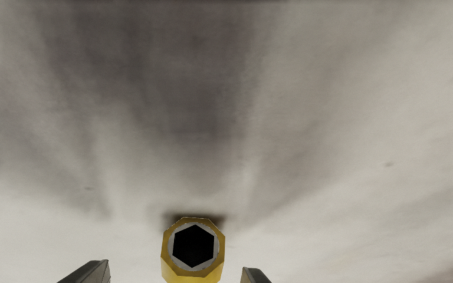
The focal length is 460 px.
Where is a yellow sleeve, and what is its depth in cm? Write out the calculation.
Position in the image: (196, 246)
Endpoints: (161, 249), (224, 249)
Size in pixels = 224 - 161 = 63 px
Actual size ≈ 2.0 cm
Depth = focal length * actual size / size in pixels = 460 * 2.0 / 63 = 14.6 cm
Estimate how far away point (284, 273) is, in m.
0.190
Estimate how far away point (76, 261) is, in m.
0.187
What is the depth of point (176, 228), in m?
0.147
